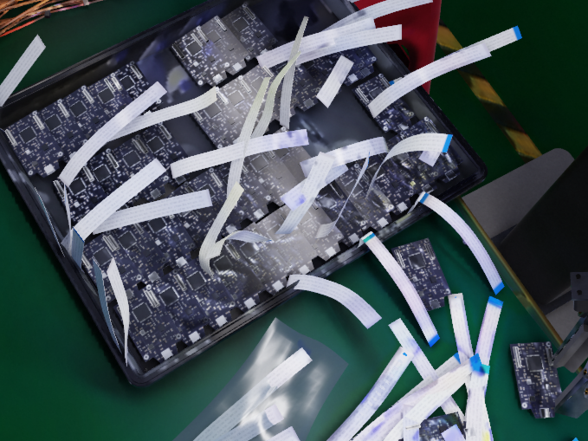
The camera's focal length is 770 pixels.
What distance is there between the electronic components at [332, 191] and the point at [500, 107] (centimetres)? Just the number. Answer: 120.1
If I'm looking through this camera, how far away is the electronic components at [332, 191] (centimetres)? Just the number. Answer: 79.0
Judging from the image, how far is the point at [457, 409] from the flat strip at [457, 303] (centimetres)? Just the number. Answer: 10.3
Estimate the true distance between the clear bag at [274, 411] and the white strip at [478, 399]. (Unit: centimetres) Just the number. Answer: 19.1
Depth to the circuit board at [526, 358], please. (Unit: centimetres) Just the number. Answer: 74.3
